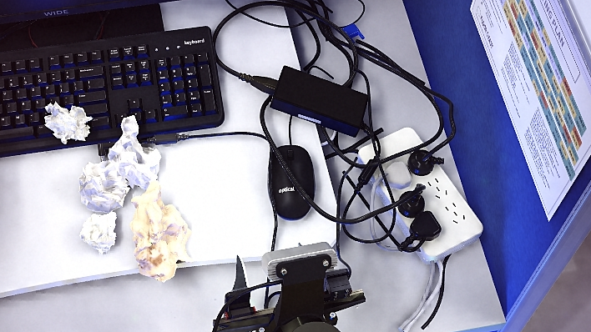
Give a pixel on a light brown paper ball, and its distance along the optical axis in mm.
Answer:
[164, 249], 1141 mm

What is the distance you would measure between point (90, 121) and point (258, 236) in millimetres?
280

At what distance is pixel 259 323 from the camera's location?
38.53 inches

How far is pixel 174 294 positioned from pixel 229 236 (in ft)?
0.35

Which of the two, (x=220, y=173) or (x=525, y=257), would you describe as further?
(x=220, y=173)

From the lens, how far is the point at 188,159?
123.8cm

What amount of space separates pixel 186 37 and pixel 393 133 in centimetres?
32.2

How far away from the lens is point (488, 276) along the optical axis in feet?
4.01

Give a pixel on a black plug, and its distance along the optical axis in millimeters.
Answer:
[426, 221], 1204 millimeters

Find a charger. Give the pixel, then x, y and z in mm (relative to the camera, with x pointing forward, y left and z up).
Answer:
[291, 93], at (1259, 5, 100)

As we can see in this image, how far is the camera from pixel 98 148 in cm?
122.2

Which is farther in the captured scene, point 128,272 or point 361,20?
point 361,20

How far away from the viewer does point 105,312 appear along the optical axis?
1185 millimetres

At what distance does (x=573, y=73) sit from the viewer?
2.857 ft

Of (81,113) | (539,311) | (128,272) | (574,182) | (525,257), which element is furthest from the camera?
(539,311)

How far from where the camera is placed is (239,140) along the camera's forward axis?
125.6 cm

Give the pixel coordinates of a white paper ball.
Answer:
[124,160]

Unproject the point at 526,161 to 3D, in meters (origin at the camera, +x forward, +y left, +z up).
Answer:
(1.037, -0.261, 0.005)

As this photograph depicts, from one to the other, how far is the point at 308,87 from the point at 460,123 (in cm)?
21.5

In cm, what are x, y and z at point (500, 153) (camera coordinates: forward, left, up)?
(111.8, -24.9, 1.6)

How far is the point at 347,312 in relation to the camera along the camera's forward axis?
119.3cm
